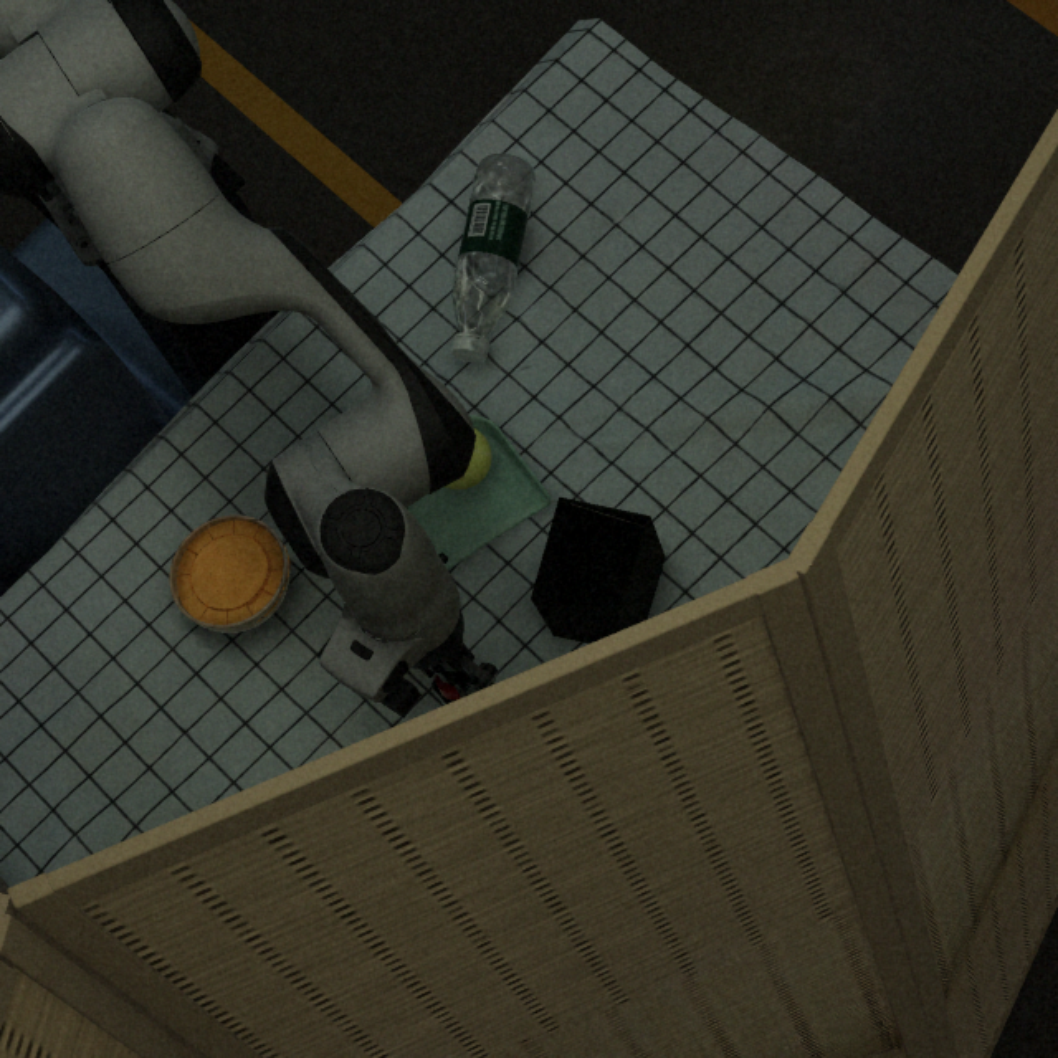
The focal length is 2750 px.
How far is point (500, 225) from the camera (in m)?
2.73
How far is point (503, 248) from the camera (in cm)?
272.4
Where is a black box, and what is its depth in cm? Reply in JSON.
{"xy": [619, 551], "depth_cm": 261.7}
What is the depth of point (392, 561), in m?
2.20
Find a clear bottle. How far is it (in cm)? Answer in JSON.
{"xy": [501, 233], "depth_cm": 272.7}
